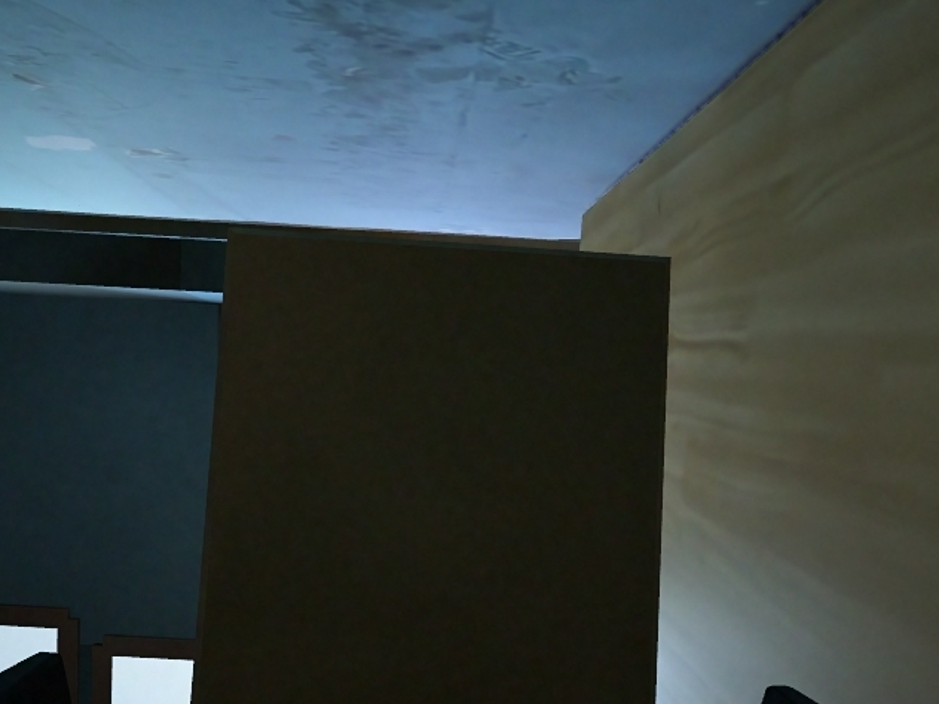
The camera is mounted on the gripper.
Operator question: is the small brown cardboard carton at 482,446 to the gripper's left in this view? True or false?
false
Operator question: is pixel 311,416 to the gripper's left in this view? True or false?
true
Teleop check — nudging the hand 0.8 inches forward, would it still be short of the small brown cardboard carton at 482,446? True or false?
true
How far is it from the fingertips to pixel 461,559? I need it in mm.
Approximately 35 millimeters.
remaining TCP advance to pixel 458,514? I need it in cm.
Pixel 458,514 is 3.8 centimeters ahead.
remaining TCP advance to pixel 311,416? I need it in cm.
It's 4.6 centimeters.
